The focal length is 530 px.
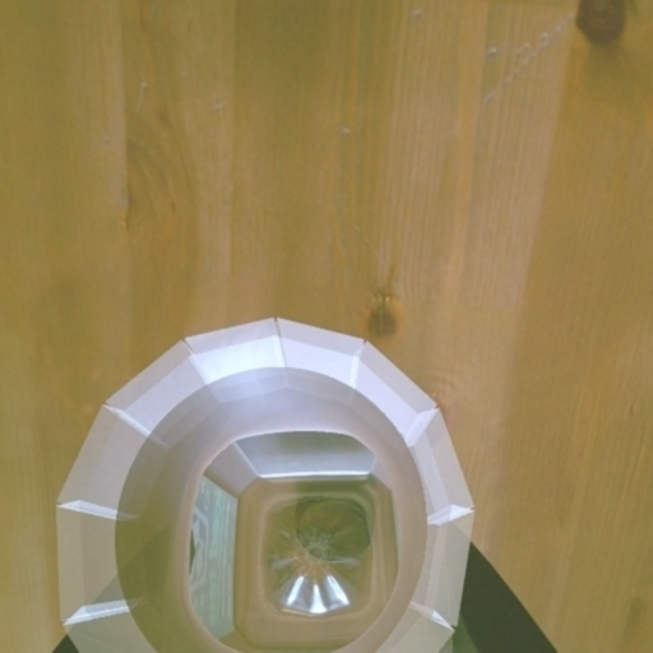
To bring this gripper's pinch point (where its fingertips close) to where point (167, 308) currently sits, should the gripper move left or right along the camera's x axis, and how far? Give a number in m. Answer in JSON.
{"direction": "left", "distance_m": 0.071}

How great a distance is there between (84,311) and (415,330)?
0.16 metres

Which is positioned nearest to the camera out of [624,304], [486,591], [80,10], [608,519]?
[486,591]

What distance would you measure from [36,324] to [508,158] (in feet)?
0.76

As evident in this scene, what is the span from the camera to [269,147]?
0.751 ft

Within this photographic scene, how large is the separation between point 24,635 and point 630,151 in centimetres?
40.8

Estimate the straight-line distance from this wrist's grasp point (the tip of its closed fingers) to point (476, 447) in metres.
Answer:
0.15

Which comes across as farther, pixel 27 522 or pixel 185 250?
pixel 27 522

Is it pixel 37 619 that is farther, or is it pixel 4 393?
pixel 37 619

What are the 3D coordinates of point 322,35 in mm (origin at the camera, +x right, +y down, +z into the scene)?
(-2, -120, 217)

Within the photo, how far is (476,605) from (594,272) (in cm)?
18.2

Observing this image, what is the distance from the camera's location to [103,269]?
0.24 meters

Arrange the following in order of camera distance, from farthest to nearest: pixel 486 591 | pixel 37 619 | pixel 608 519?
1. pixel 37 619
2. pixel 608 519
3. pixel 486 591

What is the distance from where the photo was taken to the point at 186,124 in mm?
227

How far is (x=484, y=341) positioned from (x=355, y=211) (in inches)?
3.46

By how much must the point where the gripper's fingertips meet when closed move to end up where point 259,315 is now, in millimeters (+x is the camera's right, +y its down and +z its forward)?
(-27, -62, 109)

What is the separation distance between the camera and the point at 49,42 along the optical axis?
218 millimetres

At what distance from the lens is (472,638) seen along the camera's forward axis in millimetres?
105

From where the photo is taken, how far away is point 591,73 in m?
0.22

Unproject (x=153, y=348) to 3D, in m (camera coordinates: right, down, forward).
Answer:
(-0.084, 0.011, 0.255)

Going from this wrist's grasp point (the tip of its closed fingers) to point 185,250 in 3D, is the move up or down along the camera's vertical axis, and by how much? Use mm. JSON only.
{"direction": "up", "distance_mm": 92}

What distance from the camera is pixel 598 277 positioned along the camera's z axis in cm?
24.4

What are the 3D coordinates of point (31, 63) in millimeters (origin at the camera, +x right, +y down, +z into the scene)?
(-124, -110, 220)

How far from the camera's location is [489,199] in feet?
0.77

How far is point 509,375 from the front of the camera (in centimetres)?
25.8

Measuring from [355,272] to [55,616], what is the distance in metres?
0.26

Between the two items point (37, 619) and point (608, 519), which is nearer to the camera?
point (608, 519)
